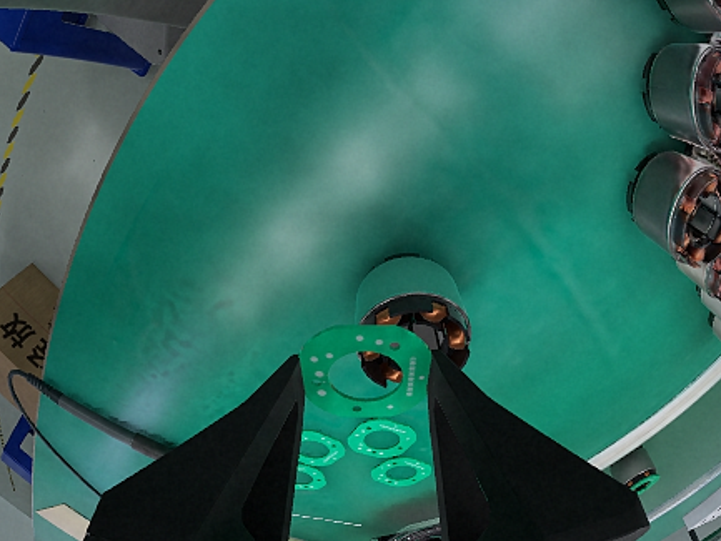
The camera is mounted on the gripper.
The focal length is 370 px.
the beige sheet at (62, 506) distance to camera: 41.2 centimeters
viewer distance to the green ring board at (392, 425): 20.8 centimeters
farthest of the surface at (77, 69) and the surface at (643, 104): the surface at (77, 69)
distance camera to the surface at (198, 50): 11.4 centimeters
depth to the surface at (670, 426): 26.1 centimeters
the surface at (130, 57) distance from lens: 64.8 centimeters
